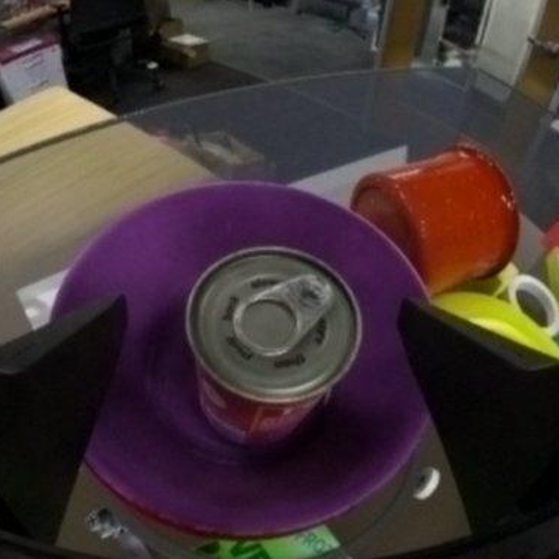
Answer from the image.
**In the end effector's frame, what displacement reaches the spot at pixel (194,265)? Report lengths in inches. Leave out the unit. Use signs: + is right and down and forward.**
-1.3, 0.9, 3.5

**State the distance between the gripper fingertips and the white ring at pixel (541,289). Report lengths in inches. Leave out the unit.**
9.9

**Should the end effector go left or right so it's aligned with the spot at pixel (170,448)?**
left

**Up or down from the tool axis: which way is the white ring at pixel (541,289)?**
down

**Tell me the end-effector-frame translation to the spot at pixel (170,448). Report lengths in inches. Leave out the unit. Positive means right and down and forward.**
-1.5, 3.1, 0.4

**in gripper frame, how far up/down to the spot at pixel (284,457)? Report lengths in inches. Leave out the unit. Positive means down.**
3.4

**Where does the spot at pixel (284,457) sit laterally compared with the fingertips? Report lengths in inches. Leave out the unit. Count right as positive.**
0.5

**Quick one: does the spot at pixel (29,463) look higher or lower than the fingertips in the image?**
lower

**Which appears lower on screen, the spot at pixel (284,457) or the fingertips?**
the spot at pixel (284,457)

